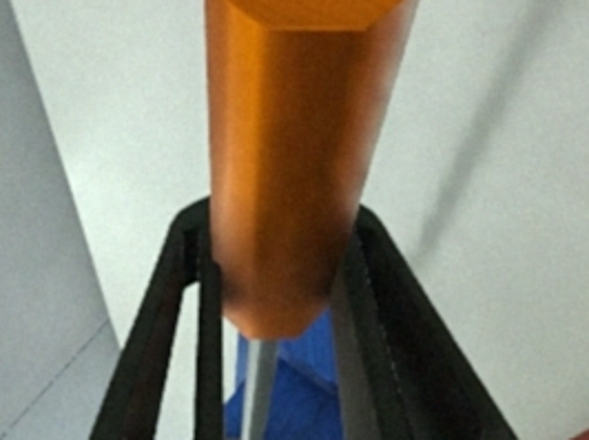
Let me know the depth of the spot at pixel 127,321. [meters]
Roughly 0.620 m
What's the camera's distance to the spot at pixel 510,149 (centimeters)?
Roughly 21.2 cm
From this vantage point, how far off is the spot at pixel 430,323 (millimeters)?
Roughly 100 mm
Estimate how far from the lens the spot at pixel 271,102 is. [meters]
Roughly 0.071 m
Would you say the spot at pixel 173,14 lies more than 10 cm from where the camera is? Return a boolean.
True
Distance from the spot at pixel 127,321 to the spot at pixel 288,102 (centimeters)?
Roughly 57.4 cm
